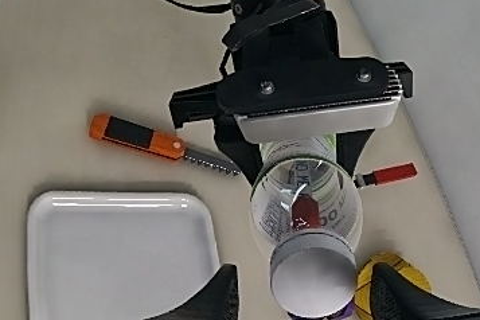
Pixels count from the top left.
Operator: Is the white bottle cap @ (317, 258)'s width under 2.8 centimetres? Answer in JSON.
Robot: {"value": false}
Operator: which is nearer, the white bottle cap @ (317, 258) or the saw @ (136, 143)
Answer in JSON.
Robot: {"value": "white bottle cap"}
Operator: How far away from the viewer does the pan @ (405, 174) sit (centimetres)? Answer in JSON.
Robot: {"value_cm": 56.0}
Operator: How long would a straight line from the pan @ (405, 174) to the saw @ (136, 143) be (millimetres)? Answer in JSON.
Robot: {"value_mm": 361}
